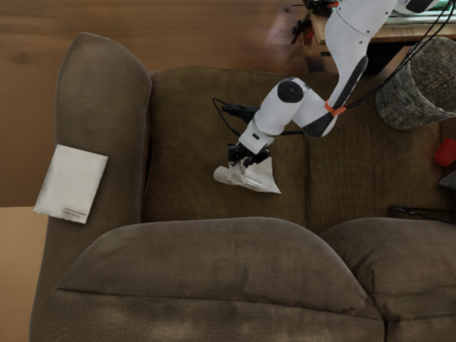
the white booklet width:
13 centimeters
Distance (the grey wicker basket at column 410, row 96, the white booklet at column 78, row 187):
104 centimeters
